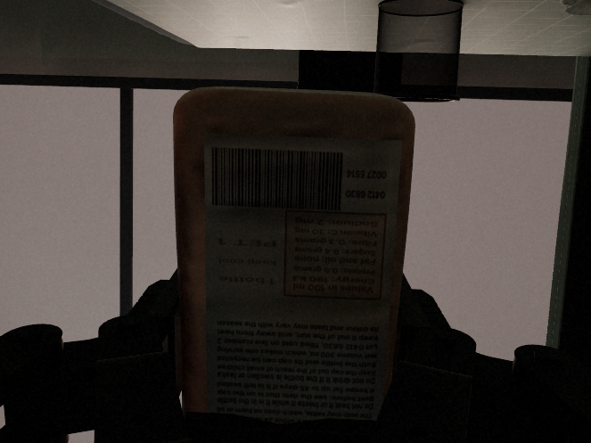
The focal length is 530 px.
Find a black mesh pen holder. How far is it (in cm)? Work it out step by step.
Position in the image: (410, 58)
Endpoints: (376, 47), (459, 50)
Size in pixels = √((459 - 376)² + (50 - 47)²) = 83 px
True size ≈ 8.1 cm
Depth = focal length · true size / size in pixels = 530 · 8.1 / 83 = 51.7 cm
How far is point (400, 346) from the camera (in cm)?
11.9
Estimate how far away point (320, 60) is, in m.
1.894
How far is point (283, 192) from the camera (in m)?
0.108
